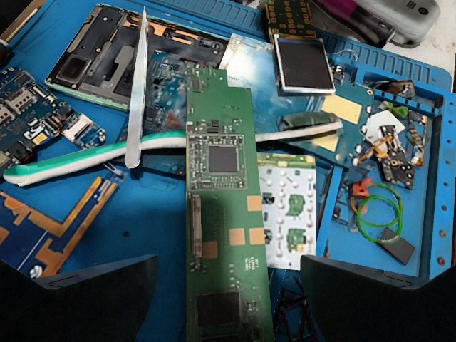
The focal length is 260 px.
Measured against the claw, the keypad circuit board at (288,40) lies right.
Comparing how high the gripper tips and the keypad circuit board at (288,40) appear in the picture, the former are lower.
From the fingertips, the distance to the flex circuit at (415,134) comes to 162 millimetres.
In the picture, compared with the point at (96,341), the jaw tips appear higher.
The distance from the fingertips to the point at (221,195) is 44 millimetres.
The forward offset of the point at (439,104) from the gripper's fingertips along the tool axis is 85 millimetres.
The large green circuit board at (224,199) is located 43 millimetres from the end effector's fingertips.
